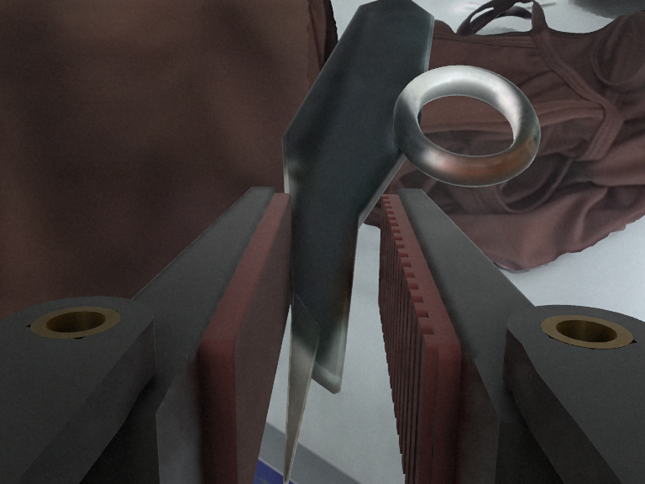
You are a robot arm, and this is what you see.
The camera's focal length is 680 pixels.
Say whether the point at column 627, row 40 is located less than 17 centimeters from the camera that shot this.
no
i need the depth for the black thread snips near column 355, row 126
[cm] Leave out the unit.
14.5
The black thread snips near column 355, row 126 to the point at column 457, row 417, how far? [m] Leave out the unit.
0.095
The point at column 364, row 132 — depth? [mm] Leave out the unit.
144
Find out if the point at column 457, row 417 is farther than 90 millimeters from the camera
no
